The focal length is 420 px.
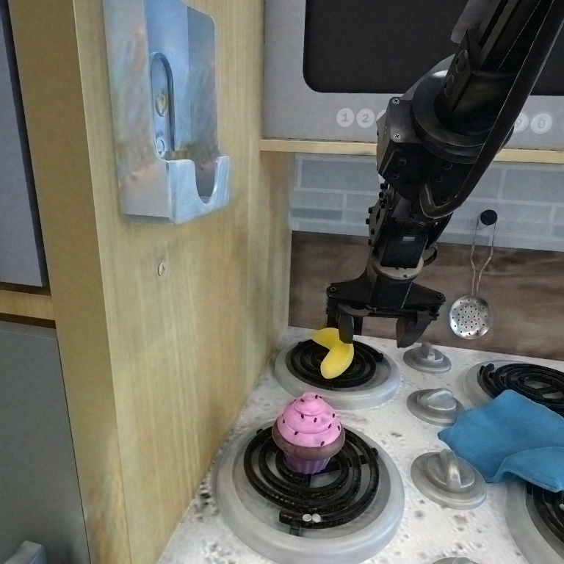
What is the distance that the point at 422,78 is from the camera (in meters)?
0.215

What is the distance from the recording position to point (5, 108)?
159mm

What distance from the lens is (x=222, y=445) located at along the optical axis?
13.85 inches

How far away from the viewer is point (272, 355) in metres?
0.501

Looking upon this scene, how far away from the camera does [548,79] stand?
31.1 centimetres

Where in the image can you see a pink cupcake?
(311, 441)

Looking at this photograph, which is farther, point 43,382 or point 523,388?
point 523,388

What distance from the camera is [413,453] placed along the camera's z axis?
35.0 cm

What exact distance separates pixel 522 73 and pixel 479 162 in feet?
0.116

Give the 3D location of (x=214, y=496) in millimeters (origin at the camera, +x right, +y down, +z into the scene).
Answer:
(-48, 153, 302)

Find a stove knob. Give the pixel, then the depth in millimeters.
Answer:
[443,474], 313 millimeters

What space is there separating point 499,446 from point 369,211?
0.225m

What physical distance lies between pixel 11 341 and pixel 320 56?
0.980 feet

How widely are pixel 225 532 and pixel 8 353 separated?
17.6 cm

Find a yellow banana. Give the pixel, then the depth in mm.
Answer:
[336,357], 417 mm

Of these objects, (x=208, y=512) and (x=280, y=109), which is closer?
(x=208, y=512)

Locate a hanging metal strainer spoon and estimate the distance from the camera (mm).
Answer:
(469, 330), 510 mm

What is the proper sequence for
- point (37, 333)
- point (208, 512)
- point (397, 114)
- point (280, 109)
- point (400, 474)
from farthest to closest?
point (280, 109) > point (400, 474) > point (208, 512) > point (397, 114) > point (37, 333)

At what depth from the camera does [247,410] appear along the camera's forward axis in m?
0.398

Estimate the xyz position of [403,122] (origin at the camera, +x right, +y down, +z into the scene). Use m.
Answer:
(0.061, -0.081, 0.214)

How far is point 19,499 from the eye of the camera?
228mm
